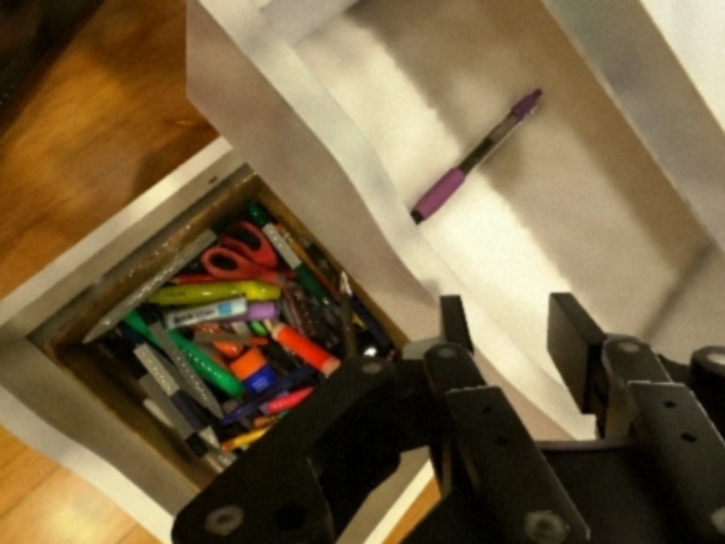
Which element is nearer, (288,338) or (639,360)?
(639,360)

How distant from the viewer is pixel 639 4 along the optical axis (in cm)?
17.0

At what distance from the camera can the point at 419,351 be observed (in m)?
0.136

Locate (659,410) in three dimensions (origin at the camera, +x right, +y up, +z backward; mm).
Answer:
(54, -25, -89)

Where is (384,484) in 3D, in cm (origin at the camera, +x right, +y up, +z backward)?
(2.1, -18.5, -45.1)

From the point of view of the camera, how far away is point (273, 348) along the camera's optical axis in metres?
0.474

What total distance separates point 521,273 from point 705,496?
0.250 m

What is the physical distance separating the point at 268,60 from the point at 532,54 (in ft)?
0.724

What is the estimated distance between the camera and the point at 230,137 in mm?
262

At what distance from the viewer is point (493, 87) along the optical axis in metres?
0.314

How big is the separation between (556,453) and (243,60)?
0.161 metres

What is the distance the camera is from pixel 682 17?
0.575 ft

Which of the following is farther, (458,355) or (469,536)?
(458,355)

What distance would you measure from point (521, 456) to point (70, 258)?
1.171ft

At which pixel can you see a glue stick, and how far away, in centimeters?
(250, 365), 44.8 centimeters

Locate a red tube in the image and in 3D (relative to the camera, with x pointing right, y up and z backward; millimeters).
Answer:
(300, 346), at (-53, -65, -455)

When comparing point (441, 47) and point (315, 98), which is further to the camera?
point (441, 47)

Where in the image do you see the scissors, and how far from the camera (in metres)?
(266, 250), 0.454 metres

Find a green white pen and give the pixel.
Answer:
(310, 278)

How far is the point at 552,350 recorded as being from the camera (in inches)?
6.31

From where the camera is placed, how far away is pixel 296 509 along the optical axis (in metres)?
0.083
